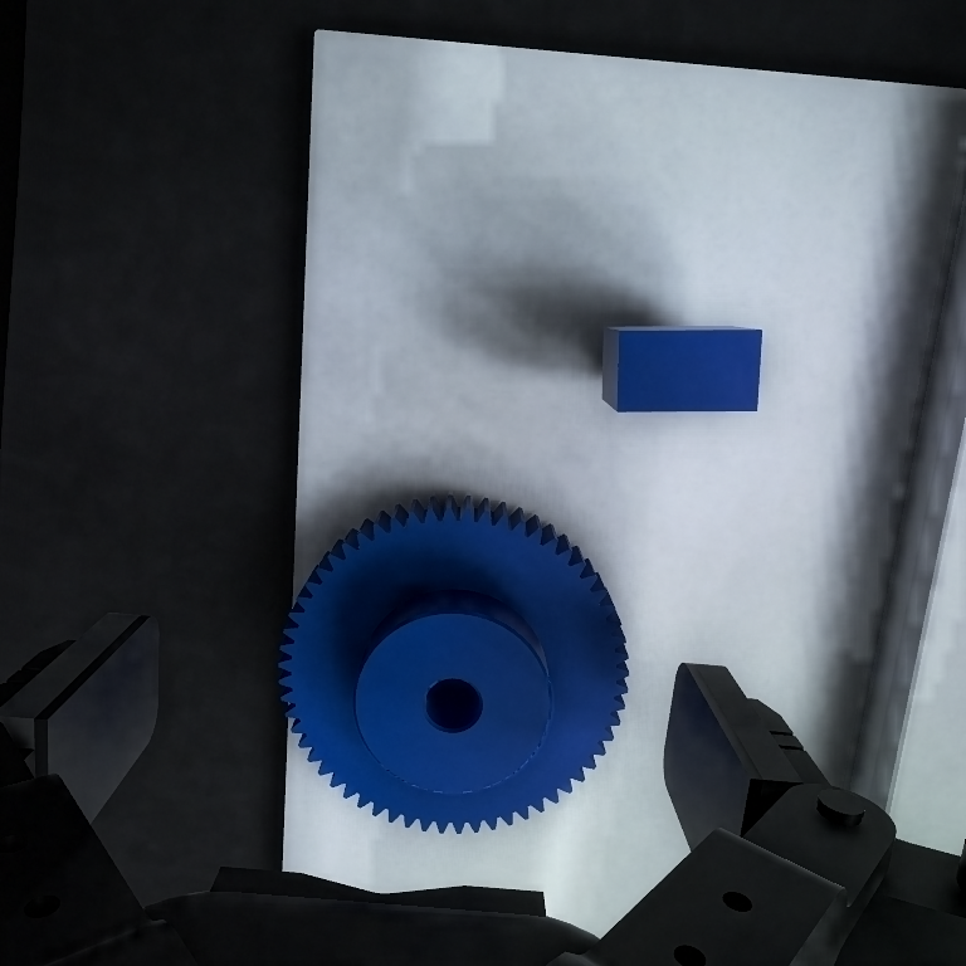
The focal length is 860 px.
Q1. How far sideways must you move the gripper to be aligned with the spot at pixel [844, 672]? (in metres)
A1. 0.081 metres to the right

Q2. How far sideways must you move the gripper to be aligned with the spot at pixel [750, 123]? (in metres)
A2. 0.056 metres to the right

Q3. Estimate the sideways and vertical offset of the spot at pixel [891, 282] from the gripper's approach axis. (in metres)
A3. 0.083 metres to the right and 0.066 metres up

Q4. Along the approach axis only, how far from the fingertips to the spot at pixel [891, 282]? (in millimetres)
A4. 16 millimetres

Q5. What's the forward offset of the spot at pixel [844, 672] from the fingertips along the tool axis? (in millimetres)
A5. 16 millimetres

